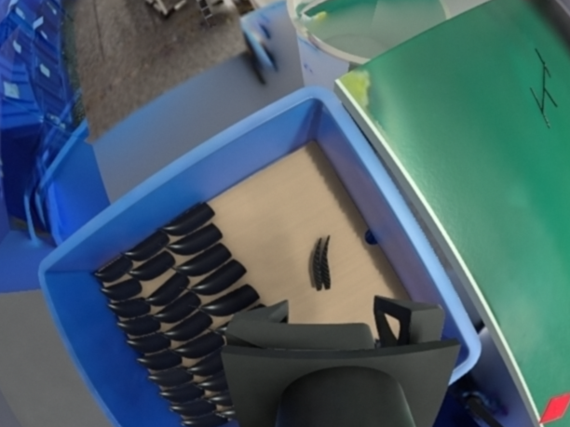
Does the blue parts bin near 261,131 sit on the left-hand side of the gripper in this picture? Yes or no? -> Yes.
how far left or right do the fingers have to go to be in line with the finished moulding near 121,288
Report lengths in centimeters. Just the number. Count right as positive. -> -37
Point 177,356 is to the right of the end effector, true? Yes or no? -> No.
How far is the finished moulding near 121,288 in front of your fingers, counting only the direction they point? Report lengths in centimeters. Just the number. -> 20
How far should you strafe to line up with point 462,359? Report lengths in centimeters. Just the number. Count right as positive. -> 17
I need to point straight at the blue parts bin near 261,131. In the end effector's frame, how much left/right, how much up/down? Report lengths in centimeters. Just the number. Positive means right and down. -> -8, -15
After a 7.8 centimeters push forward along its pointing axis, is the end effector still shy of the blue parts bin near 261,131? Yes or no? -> Yes.
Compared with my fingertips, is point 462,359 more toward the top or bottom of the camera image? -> Bottom.
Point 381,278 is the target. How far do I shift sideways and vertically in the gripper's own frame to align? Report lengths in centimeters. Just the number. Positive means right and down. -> 9, 8
